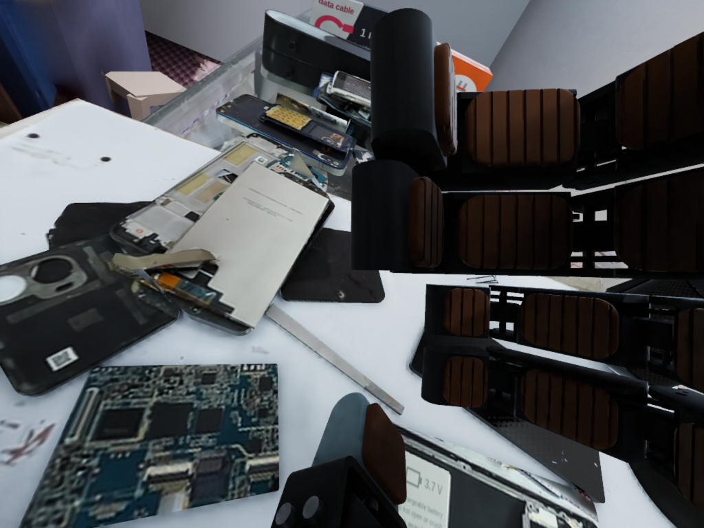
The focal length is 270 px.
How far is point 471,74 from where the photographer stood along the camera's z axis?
1.815 ft

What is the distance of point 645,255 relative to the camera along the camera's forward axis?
0.178ft

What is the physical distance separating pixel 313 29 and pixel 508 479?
23.78 inches

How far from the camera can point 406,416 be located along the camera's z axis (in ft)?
0.562

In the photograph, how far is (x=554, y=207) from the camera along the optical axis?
0.063 metres

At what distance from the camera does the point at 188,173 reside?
240mm

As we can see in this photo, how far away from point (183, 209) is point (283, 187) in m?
0.077

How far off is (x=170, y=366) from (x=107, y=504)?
0.055 meters

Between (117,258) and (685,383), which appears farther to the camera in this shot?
(117,258)

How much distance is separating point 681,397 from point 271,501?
0.156 meters

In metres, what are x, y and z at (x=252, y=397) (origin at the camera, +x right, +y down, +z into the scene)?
(-0.054, 0.073, 0.148)

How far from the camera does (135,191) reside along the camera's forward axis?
21.0 cm

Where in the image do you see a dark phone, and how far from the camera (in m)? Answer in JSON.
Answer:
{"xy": [329, 101], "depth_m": 0.377}

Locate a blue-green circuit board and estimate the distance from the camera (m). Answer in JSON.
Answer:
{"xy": [150, 437], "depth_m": 0.124}

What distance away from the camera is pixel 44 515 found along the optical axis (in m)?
0.102

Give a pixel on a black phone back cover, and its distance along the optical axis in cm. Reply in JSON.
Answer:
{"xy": [65, 287], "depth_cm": 14.9}

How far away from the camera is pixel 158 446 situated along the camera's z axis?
124 millimetres

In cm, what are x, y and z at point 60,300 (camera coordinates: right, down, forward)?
(-15.6, 1.9, 14.4)

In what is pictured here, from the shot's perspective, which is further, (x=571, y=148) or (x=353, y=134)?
(x=353, y=134)

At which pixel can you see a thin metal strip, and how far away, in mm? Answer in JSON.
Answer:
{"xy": [334, 360], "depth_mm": 175}

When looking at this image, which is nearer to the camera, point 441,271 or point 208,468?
point 441,271
